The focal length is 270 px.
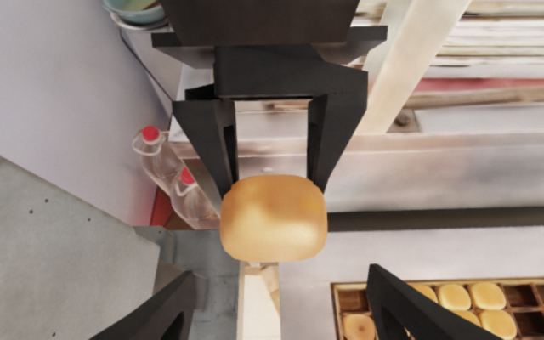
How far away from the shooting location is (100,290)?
0.390 metres

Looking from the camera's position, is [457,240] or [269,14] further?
[457,240]

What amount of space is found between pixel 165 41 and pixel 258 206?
0.282 ft

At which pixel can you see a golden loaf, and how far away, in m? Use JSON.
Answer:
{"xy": [295, 218], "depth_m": 0.131}

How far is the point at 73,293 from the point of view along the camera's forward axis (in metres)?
0.338

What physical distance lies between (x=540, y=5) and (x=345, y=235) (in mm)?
467

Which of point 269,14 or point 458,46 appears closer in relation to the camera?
point 269,14

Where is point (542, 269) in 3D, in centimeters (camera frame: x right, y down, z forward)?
(56.0, 20.5, 54.9)

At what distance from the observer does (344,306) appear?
1.822 ft

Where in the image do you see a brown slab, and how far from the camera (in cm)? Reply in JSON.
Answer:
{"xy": [470, 99], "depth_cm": 31.5}

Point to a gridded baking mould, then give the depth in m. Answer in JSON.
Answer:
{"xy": [530, 308], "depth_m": 0.516}

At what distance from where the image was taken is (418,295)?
0.254 feet

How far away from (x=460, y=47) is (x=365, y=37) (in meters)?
0.223

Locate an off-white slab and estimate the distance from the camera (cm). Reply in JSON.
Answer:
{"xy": [504, 53], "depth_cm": 26.4}

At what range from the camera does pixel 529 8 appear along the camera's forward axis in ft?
0.730

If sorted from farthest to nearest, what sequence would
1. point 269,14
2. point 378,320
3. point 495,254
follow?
point 495,254 → point 378,320 → point 269,14

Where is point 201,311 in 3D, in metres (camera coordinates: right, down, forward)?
(-0.262, 0.523, 0.981)

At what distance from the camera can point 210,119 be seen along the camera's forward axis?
0.122 m

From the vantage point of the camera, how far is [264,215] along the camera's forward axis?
0.131m

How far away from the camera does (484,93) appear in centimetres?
31.6

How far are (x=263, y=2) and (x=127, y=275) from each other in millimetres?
521
